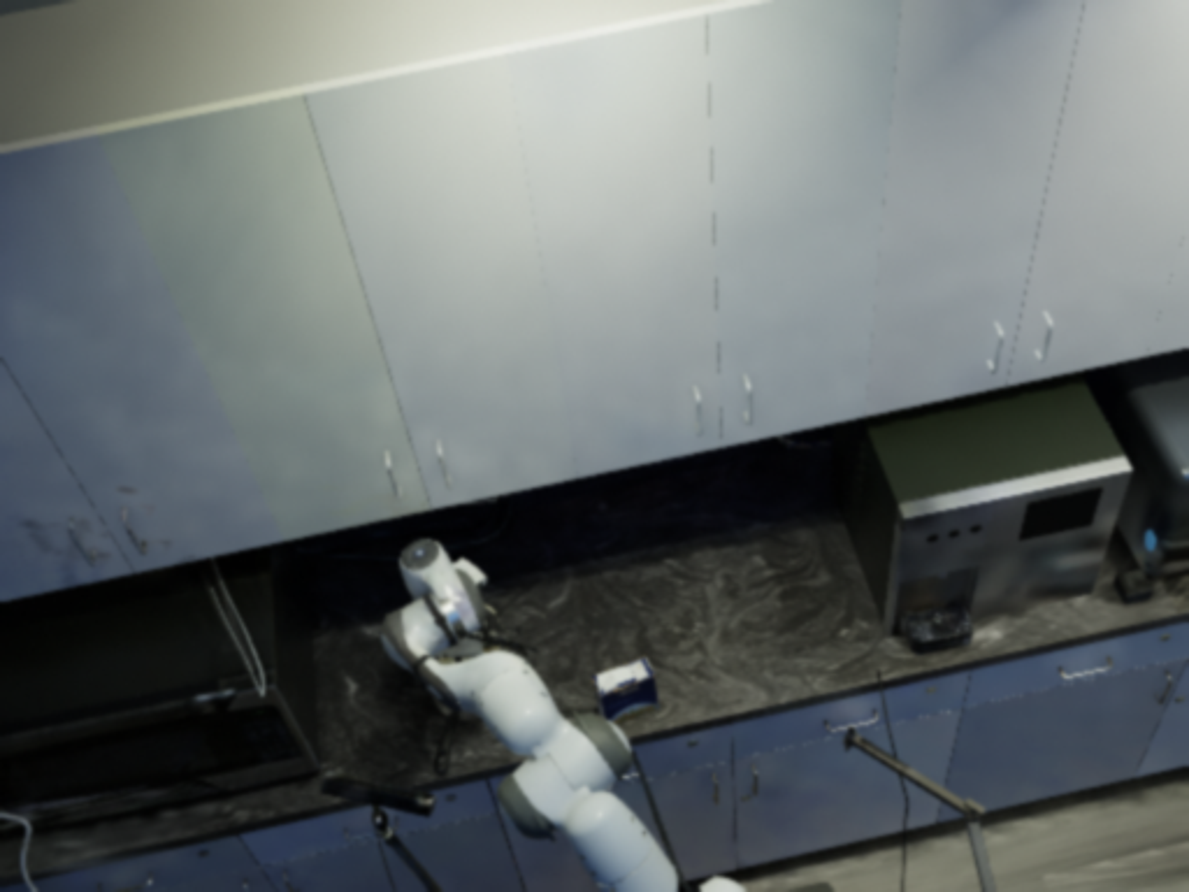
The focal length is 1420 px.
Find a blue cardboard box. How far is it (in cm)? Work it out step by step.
Pixel: (625, 695)
Edge pixels: (597, 703), (654, 681)
Apparent size = sqrt((654 - 597)^2 + (703 - 681)^2) = 61 px
Actual size ≈ 11.8 cm
Distance from the camera = focal length * actual size / apparent size = 1420 * 11.8 / 61 = 274.7 cm
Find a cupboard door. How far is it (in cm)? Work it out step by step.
Pixel: (326, 396)
Edge pixels: (192, 340), (362, 288)
Apparent size = sqrt((362 - 192)^2 + (340 - 288)^2) = 178 px
Actual size ≈ 26.5 cm
Distance from the camera = focal length * actual size / apparent size = 1420 * 26.5 / 178 = 211.4 cm
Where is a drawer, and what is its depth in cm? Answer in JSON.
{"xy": [354, 832], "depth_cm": 282.7}
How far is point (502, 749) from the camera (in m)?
2.74
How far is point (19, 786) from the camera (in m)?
2.57
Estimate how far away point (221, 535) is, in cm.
248.0
